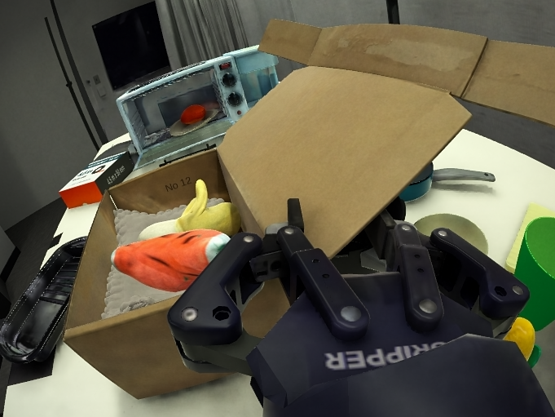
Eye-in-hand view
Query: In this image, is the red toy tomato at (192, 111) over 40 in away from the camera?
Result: No.
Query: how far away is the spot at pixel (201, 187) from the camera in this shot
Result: Approx. 12.0 in.
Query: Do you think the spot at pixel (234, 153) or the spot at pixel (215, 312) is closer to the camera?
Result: The spot at pixel (215, 312).
